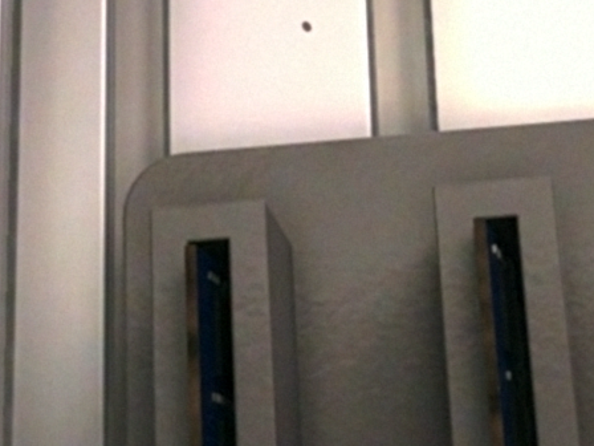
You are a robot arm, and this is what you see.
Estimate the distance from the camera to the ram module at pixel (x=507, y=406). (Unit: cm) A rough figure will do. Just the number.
19
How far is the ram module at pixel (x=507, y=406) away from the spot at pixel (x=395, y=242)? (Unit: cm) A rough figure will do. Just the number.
4
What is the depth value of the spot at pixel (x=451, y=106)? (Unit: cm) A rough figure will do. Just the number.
23
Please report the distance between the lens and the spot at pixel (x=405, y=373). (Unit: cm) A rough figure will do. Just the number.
22
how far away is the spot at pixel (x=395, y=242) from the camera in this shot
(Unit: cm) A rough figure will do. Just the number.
22
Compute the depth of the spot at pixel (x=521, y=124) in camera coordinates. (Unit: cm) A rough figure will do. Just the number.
23
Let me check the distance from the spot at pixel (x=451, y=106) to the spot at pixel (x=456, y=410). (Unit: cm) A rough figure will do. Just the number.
6
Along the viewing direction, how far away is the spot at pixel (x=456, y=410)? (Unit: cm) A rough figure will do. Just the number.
19
